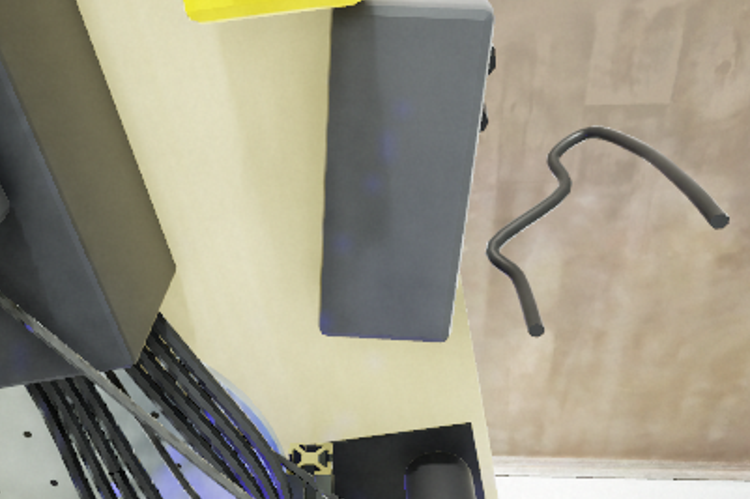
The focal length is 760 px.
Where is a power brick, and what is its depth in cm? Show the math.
Location: (410, 249)
Opposite edges: (323, 160), (473, 168)
Size in pixels = sqrt((473 - 323)^2 + (168 - 160)^2) = 150 px
Actual size: about 6.4 cm
Depth = focal length * actual size / size in pixels = 760 * 6.4 / 150 = 32.4 cm
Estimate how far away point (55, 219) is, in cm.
28.9
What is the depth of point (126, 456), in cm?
40.8
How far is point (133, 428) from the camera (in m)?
0.44
